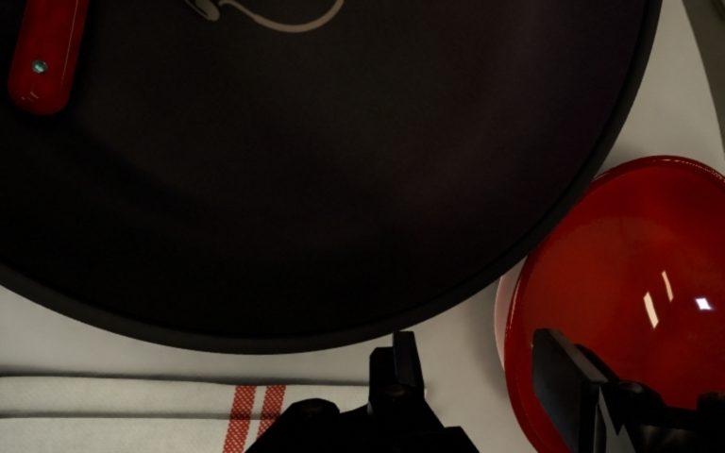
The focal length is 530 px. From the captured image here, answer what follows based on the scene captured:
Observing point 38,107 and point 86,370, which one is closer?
point 38,107

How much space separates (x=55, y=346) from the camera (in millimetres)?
220

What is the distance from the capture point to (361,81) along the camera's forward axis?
0.243 m

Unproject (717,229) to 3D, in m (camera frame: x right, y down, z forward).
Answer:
(0.189, 0.002, 0.280)

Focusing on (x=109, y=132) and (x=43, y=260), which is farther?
(x=109, y=132)

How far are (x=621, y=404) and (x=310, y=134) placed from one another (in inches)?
6.64

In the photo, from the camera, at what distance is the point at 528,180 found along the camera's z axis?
243mm

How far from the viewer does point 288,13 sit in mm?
228

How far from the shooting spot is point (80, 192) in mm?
206

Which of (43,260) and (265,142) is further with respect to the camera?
(265,142)

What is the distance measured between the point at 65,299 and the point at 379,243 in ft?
0.426

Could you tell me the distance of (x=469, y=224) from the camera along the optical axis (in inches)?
9.59

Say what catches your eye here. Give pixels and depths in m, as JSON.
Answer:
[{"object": "red-handled utensil", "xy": [53, 23], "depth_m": 0.190}]

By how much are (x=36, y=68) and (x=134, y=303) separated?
0.093 m

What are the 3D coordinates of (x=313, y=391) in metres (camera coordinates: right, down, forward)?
(-0.024, 0.080, 0.257)

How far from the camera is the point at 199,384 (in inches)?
9.39

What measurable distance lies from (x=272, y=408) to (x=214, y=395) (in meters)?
0.028

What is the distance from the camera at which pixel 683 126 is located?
0.318 metres
